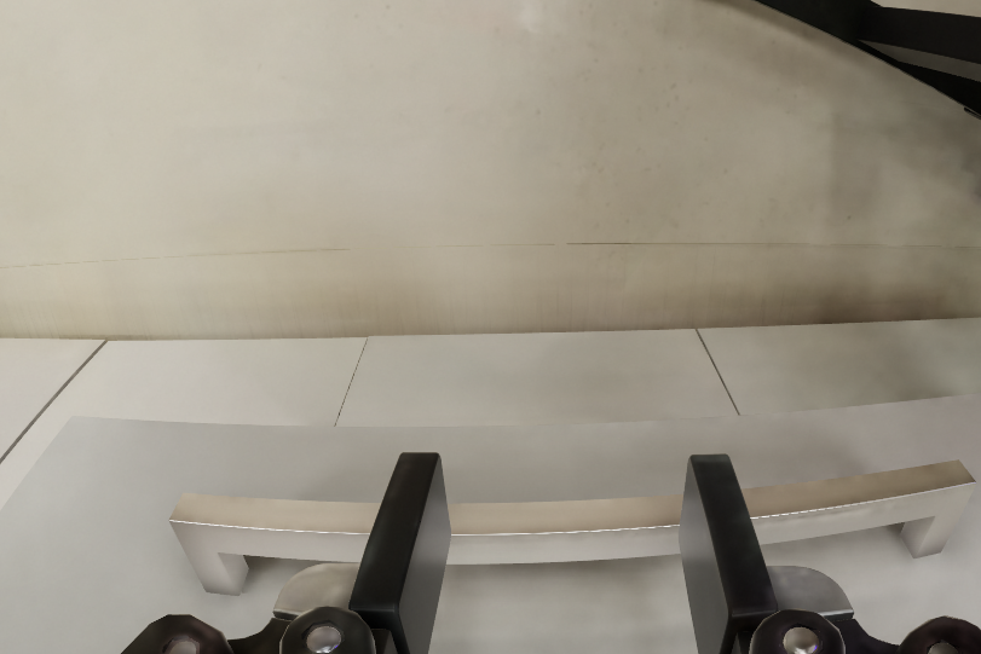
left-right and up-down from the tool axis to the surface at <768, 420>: 8.2 cm right and 6.5 cm down
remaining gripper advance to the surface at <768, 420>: 11.6 cm
